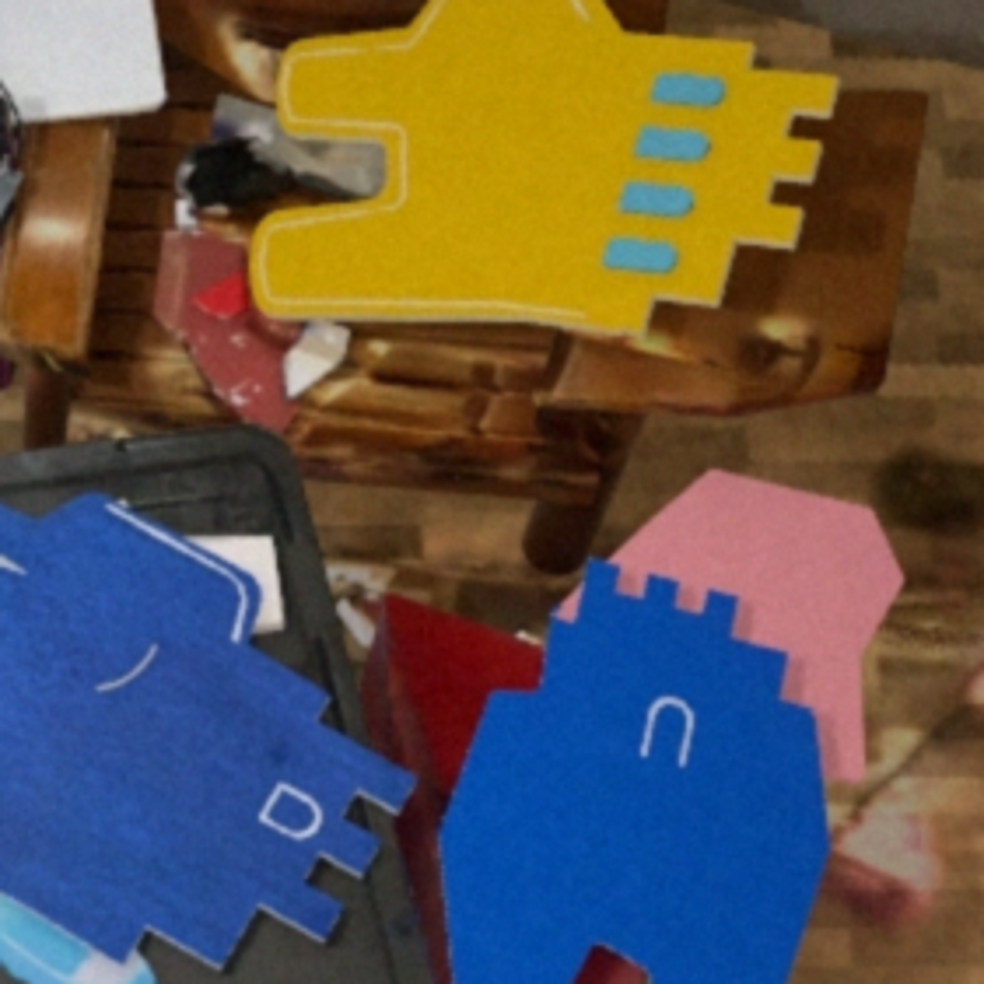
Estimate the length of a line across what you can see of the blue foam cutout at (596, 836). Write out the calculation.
Physical size ≈ 41.4 cm
Edge pixels: (455, 791), (811, 906)
Size in pixels = √((811 - 455)² + (906 - 791)²) = 374 px
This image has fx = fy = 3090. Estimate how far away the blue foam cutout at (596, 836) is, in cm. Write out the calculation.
Distance = focal length · physical size / size in pixels = 3090 · 41.4 / 374 = 342.0 cm
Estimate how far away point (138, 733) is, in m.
3.378
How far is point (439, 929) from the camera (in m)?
3.449
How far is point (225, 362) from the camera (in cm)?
375.9
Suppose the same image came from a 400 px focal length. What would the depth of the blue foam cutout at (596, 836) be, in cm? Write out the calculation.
Distance = focal length · physical size / size in pixels = 400 · 41.4 / 374 = 44.3 cm
